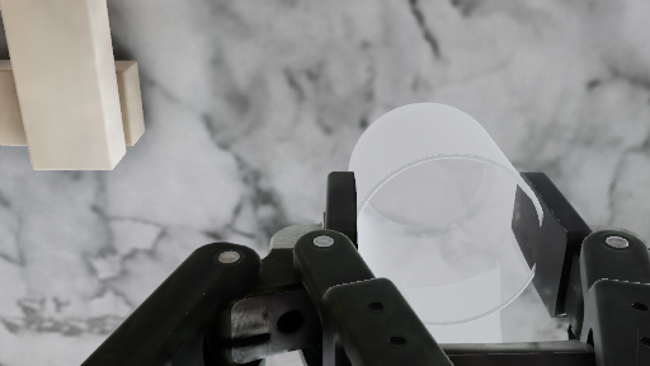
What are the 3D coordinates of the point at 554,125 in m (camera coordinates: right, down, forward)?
(0.078, -0.020, 0.221)

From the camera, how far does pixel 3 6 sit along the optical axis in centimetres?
17.6

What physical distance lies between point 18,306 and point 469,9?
0.200 meters

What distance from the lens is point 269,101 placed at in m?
0.218

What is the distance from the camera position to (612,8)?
205 mm

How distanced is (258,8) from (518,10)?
0.083 meters

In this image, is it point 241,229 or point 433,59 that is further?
point 241,229

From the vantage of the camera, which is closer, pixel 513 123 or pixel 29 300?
pixel 513 123

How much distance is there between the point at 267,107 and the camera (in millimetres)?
219

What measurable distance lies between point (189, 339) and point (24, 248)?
0.538 feet

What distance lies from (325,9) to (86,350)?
16.4 centimetres

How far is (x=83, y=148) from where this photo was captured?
19.2cm

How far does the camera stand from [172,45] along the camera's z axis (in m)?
0.211

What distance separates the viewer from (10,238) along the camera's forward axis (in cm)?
23.9

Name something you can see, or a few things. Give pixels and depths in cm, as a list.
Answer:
- wooden block (69, 74): 18.4 cm

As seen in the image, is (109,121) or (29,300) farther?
(29,300)

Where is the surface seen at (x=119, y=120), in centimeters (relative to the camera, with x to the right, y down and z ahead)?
(-6.4, -2.0, 20.2)

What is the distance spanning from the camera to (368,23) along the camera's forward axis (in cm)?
20.8
